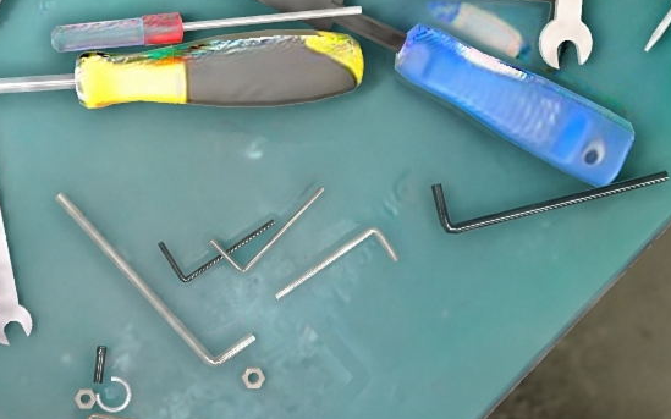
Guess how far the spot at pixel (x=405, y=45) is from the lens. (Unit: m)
0.669 meters
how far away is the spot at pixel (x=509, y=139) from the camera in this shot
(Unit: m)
0.683 meters
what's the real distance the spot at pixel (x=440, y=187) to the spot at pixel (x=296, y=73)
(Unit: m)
0.086 meters
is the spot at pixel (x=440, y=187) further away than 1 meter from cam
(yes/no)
no
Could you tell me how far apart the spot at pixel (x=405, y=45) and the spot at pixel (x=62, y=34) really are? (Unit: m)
0.140 meters
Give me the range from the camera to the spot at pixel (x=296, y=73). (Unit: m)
0.647 meters
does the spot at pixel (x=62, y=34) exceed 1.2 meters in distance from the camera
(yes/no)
no
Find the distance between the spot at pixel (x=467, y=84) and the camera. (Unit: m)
0.669 meters
